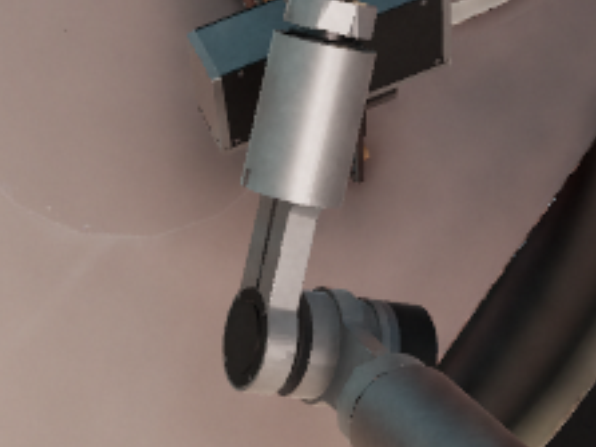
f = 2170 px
the spot at pixel x=538, y=49 depth value: 5.0 feet
viewer distance to the spot at pixel x=129, y=220: 4.8 feet
range to the spot at pixel x=554, y=343: 4.6 feet
camera range to the spot at pixel x=97, y=175: 4.9 feet
